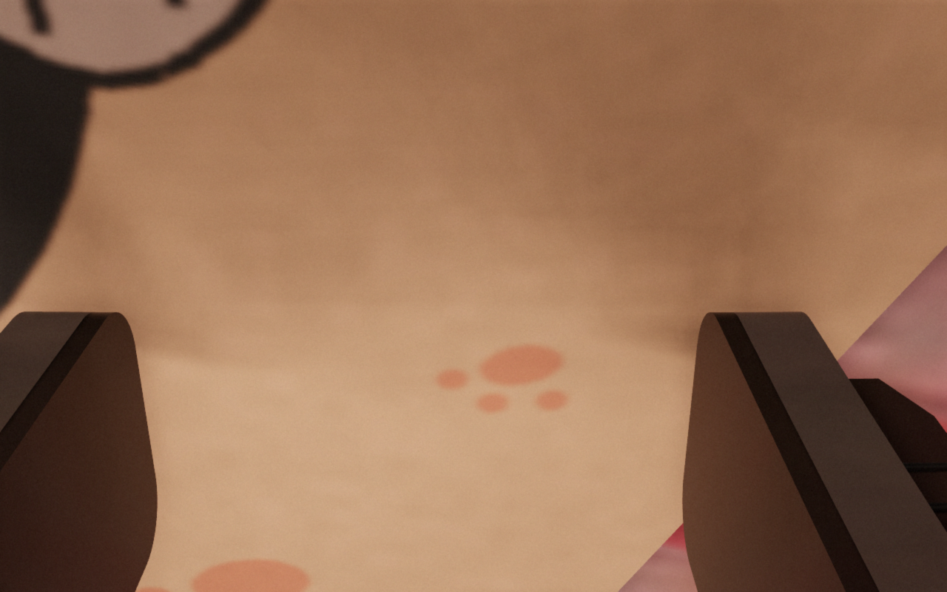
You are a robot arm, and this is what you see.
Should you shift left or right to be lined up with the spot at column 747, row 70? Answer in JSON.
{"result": "right"}
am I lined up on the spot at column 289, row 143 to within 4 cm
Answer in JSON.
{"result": true}
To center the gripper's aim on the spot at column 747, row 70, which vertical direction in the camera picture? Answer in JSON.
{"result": "up"}
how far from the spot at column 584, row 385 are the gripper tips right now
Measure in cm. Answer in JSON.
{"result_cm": 2.5}
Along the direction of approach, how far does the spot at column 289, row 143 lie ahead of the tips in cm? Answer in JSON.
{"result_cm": 1.2}
